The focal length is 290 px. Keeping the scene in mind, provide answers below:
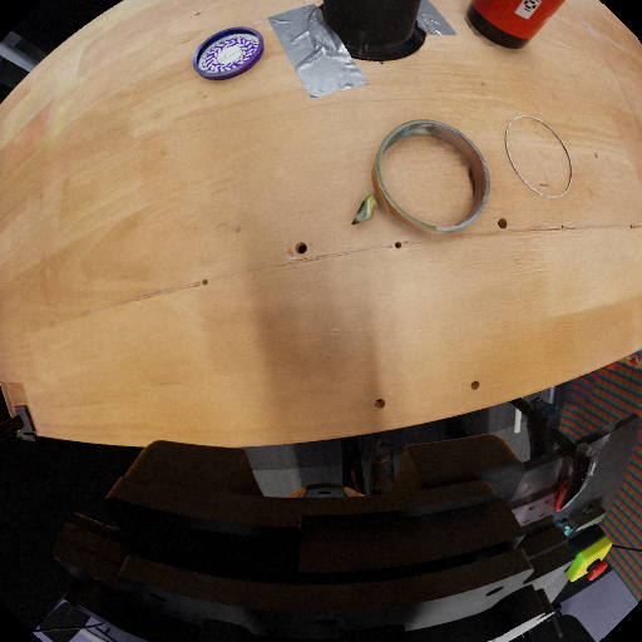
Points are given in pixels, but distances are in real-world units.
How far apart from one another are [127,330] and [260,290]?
0.13 m

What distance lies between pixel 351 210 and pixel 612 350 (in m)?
0.31

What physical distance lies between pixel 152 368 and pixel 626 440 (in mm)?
609

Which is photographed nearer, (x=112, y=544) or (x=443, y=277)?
(x=112, y=544)

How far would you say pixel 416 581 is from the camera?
2.1 centimetres

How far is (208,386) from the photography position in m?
0.23

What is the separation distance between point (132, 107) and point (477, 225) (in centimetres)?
33.1

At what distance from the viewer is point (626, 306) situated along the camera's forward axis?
190 millimetres

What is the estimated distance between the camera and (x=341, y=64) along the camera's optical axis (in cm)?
17.6

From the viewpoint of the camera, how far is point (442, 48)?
166mm

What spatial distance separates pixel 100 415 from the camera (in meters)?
0.24

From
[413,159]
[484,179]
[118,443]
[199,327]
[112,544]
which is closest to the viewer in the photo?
[112,544]

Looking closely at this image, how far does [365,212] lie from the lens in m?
0.19

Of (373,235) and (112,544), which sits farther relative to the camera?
(373,235)

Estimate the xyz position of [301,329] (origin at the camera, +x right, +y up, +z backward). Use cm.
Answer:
(-1.4, -0.6, -21.3)

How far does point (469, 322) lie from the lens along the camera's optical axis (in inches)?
8.06

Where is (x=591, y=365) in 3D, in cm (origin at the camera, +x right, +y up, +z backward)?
(27.1, -4.5, -20.3)
